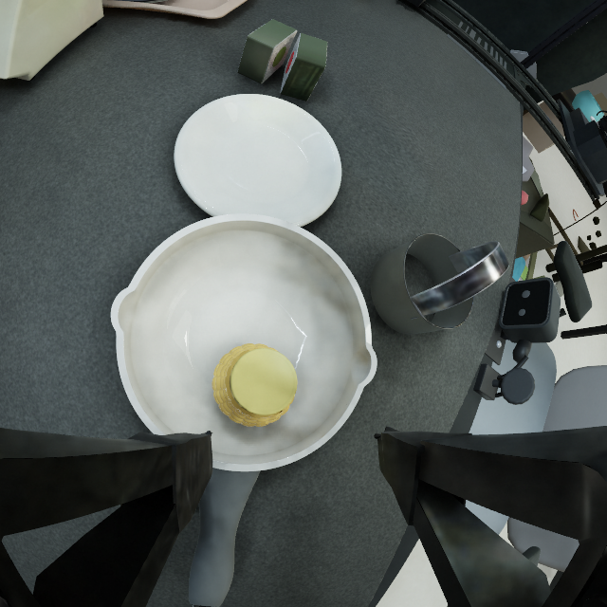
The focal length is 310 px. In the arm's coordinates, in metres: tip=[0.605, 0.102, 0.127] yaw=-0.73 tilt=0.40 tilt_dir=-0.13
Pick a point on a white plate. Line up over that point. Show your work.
White plate: pixel (233, 176)
Spot straight below the gripper: (264, 418)
Gap right in the image ≈ -0.016 m
Gap up in the image ≈ 0.128 m
Image right, in the arm's axes = (cos(yaw), sin(yaw)) = (cos(-0.73), sin(-0.73)) = (0.745, -0.667)
Image up, in the arm's axes = (-sin(yaw), cos(yaw)) = (0.667, 0.745)
Move = gap right × image right + gap up × image up = -0.016 × (0.745, -0.667) + 0.128 × (0.667, 0.745) = (0.073, 0.106) m
New position = tip + move = (0.605, 0.102) + (0.073, 0.106) = (0.678, 0.208) m
Length of the move = √(0.073² + 0.106²) = 0.129 m
Already lined up (within 0.02 m)? 0.129 ≥ 0.02, so no
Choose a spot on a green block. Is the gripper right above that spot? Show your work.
Green block: pixel (303, 70)
Spot straight below the gripper: (264, 418)
Gap right in the image ≈ 0.016 m
Gap up in the image ≈ 0.208 m
Image right, in the arm's axes = (cos(yaw), sin(yaw)) = (cos(-0.73), sin(-0.73)) = (0.745, -0.667)
Image up, in the arm's axes = (-sin(yaw), cos(yaw)) = (0.667, 0.745)
Move = gap right × image right + gap up × image up = 0.016 × (0.745, -0.667) + 0.208 × (0.667, 0.745) = (0.151, 0.144) m
New position = tip + move = (0.605, 0.102) + (0.151, 0.144) = (0.756, 0.246) m
Length of the move = √(0.151² + 0.144²) = 0.209 m
Lined up (within 0.02 m)? 0.209 ≥ 0.02, so no
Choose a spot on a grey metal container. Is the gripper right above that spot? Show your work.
Grey metal container: pixel (392, 299)
Spot straight below the gripper: (264, 418)
Gap right in the image ≈ 0.071 m
Gap up in the image ≈ 0.059 m
Image right, in the arm's axes = (cos(yaw), sin(yaw)) = (cos(-0.73), sin(-0.73)) = (0.745, -0.667)
Image up, in the arm's axes = (-sin(yaw), cos(yaw)) = (0.667, 0.745)
Move = gap right × image right + gap up × image up = 0.071 × (0.745, -0.667) + 0.059 × (0.667, 0.745) = (0.092, -0.003) m
New position = tip + move = (0.605, 0.102) + (0.092, -0.003) = (0.697, 0.099) m
Length of the move = √(0.092² + (-0.003)²) = 0.092 m
Lined up (within 0.02 m)? 0.092 ≥ 0.02, so no
